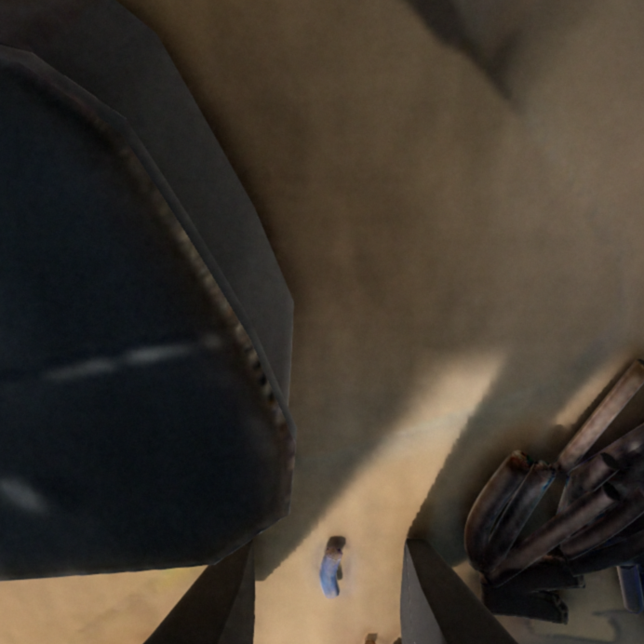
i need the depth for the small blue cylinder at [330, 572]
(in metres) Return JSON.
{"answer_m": 0.110}
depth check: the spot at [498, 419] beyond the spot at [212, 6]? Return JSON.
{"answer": true}
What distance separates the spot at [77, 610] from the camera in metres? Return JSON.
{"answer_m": 0.121}
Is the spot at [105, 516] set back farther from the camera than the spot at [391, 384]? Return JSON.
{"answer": false}
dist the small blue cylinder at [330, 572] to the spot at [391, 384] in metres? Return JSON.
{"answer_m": 0.035}
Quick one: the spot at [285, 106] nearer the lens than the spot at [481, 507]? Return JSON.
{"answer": true}
